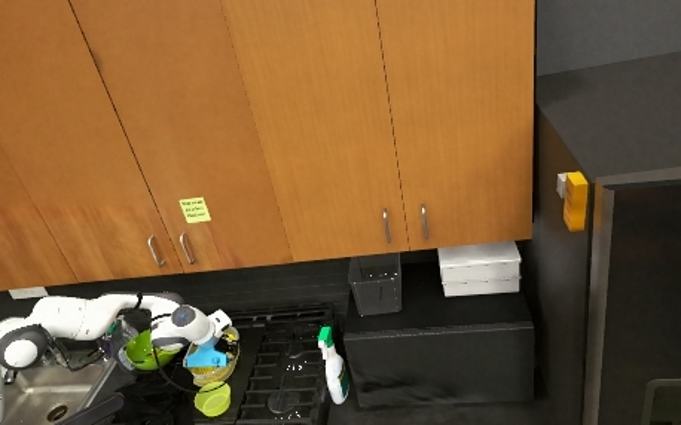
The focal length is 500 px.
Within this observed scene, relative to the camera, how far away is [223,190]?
1.43 metres

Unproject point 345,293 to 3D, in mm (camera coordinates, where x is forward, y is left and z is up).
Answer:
(1934, -20, -320)

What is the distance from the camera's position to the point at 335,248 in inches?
58.34

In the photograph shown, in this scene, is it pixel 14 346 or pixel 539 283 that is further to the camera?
pixel 539 283

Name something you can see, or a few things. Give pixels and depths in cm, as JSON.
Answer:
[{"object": "microwave", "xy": [472, 369], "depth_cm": 145.7}, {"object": "yellow green bowl", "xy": [207, 404], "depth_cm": 161.1}, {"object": "cabinet door", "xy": [330, 205], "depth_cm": 141.3}, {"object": "stove grate", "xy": [250, 393], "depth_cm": 162.1}]

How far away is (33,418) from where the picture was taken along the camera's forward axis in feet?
6.66

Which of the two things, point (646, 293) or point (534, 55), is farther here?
point (534, 55)

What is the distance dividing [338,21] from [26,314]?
1940 millimetres

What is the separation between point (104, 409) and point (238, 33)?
874 millimetres

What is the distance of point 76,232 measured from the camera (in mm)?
1556

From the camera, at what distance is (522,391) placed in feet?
4.86

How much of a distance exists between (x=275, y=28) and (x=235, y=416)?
115.0 cm

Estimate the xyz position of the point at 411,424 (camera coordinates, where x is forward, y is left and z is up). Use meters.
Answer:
(1.517, -0.220, -0.662)

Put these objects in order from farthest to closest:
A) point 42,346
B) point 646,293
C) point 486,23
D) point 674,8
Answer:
point 674,8
point 42,346
point 486,23
point 646,293

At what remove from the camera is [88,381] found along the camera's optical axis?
2108mm

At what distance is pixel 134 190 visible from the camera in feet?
4.78

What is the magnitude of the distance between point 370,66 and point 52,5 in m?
0.79

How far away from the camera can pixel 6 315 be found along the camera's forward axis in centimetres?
219.6
